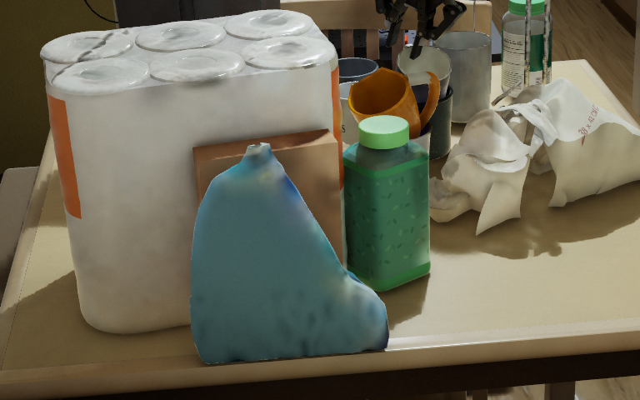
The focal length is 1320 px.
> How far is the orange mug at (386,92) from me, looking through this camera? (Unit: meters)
About 1.79m.
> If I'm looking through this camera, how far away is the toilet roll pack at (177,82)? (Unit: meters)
About 1.38m.
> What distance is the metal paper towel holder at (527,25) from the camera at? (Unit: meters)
About 1.94m.
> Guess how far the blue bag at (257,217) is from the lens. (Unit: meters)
About 1.35m.
